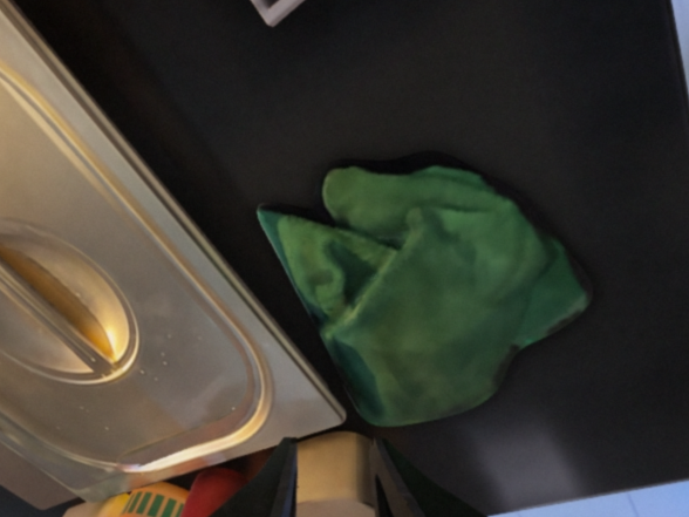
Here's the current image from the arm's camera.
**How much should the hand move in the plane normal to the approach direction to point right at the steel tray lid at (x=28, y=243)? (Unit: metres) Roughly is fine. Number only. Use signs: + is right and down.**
-0.18, -0.05

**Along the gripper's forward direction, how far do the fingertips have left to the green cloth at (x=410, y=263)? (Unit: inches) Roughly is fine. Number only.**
3

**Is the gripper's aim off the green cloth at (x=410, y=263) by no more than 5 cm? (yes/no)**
no

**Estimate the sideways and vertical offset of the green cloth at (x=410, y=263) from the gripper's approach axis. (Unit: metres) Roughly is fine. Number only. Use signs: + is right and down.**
0.05, -0.05

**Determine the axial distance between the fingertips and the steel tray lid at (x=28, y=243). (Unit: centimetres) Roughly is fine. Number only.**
11

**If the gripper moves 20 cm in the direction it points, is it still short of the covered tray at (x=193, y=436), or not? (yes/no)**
no

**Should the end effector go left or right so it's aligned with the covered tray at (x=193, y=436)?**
left

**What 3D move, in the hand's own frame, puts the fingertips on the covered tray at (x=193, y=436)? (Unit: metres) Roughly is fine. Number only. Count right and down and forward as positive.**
-0.10, 0.10, 0.12

